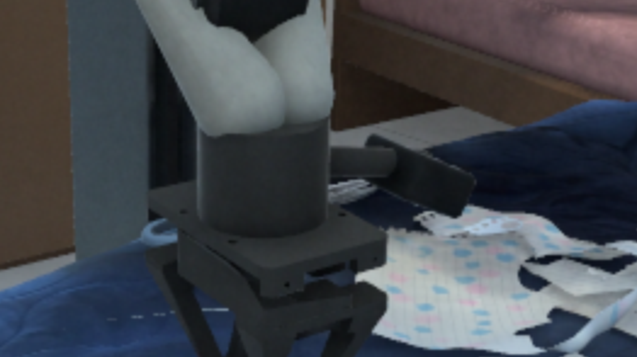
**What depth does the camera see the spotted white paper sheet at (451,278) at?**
~87cm

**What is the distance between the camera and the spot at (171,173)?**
~117cm

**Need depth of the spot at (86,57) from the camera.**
~117cm

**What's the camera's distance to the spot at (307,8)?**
~54cm

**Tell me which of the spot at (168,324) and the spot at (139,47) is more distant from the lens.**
the spot at (139,47)

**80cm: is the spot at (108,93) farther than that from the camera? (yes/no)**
yes

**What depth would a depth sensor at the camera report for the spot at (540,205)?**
~101cm

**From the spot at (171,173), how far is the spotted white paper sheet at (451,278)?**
~39cm

